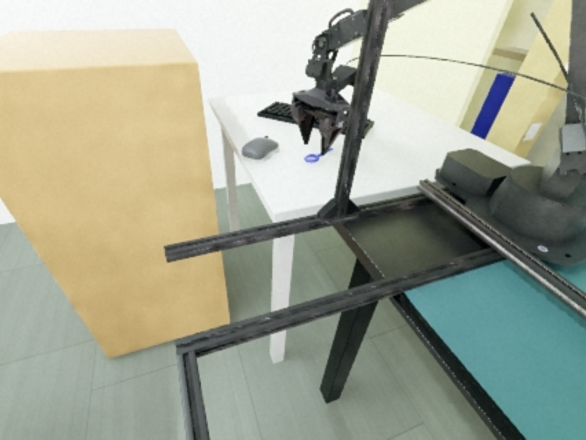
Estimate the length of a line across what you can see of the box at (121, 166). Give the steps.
Real size ≈ 50.5 cm
Opposite edges: (23, 232), (203, 112)
Size in pixels = √((203 - 23)² + (232 - 112)²) = 216 px
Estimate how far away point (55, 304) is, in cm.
125.8
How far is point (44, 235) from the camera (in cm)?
72.0
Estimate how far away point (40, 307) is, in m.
1.245
